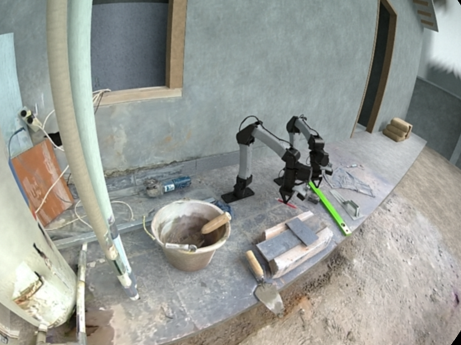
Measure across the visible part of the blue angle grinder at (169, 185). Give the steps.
True size ≈ 26.7 cm
Endpoints: (145, 188), (191, 184)
Apparent size = √((191 - 145)² + (188 - 184)²) = 46 px
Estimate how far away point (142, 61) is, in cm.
159.9
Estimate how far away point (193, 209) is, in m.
0.853
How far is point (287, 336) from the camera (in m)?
0.583
